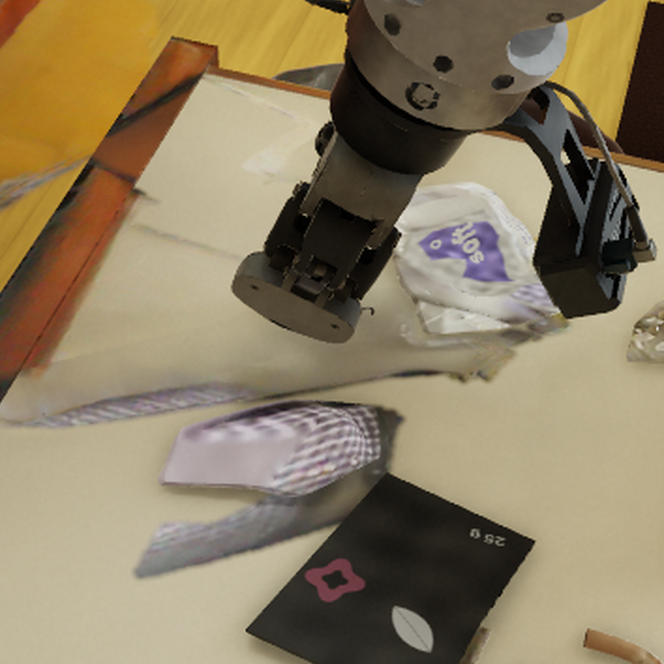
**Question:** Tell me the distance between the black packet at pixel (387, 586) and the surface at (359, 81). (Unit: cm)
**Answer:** About 20.7 centimeters.

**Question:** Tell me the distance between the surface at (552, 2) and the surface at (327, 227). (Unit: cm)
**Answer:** About 14.9 centimeters.

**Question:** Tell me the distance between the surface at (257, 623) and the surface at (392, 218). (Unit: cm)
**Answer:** About 17.3 centimeters.

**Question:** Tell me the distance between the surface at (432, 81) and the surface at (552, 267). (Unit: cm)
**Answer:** About 11.4 centimeters.

